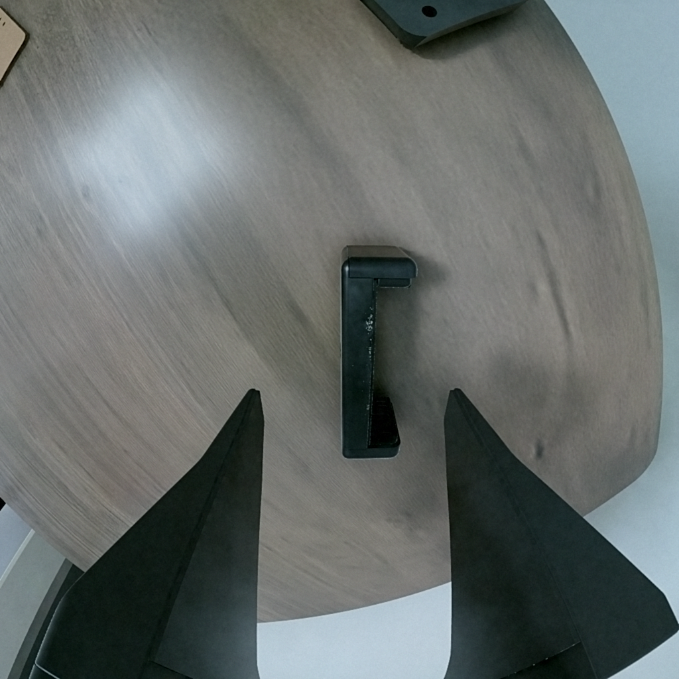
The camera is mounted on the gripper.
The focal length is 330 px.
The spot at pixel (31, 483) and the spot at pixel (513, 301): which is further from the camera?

The spot at pixel (31, 483).

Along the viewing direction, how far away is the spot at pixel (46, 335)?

150 mm.

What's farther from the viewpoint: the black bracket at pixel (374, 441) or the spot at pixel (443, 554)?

The spot at pixel (443, 554).

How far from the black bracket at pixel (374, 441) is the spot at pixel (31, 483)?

359 mm.

